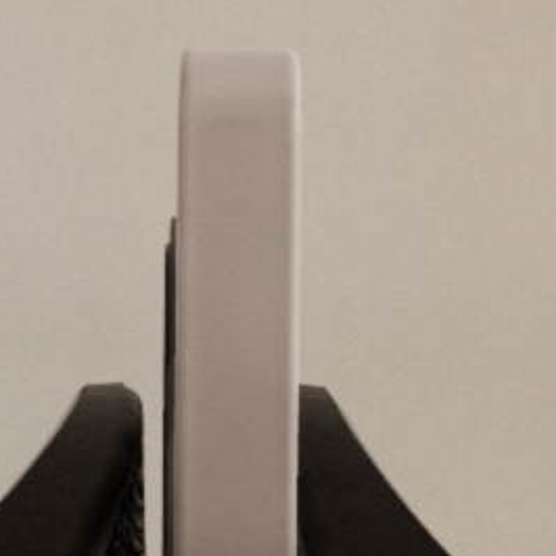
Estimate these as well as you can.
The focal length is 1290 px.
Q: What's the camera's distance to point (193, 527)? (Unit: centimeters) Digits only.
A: 8.5
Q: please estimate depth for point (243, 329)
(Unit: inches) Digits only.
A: 3.3
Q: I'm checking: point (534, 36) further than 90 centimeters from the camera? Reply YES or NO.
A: NO
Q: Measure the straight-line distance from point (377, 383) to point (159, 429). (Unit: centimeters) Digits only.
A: 8.3
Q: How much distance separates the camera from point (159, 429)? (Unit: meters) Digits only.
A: 0.485
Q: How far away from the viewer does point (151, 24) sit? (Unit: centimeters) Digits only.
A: 38.9
